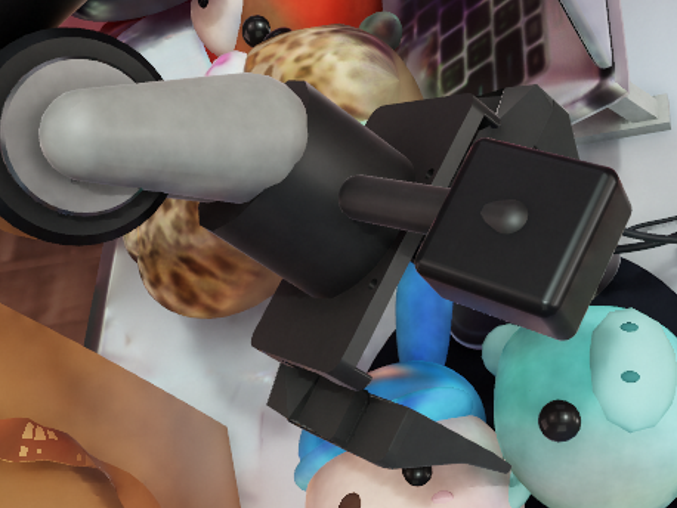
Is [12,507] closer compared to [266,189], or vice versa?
[266,189]

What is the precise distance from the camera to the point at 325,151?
285mm

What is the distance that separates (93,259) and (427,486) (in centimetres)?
143.3

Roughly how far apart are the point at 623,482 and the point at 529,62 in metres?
0.189

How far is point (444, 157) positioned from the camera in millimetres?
300

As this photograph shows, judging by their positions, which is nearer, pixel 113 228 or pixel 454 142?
pixel 113 228

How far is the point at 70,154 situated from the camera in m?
0.236

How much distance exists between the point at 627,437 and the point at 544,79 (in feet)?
0.530

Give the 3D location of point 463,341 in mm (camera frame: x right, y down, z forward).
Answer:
(64, 45, 488)

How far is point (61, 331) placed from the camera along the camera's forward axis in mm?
1684

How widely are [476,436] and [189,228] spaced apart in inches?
7.26

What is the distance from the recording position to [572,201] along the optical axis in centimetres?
23.2

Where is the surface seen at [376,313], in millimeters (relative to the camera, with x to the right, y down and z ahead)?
(12, 18, 291)

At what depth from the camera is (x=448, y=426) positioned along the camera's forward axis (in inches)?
15.49

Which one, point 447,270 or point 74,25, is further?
point 74,25

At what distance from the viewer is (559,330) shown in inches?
9.16

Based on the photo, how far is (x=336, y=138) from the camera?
28.9cm

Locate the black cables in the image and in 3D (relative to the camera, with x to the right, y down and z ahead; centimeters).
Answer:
(627,232), at (12.2, -0.9, 40.1)
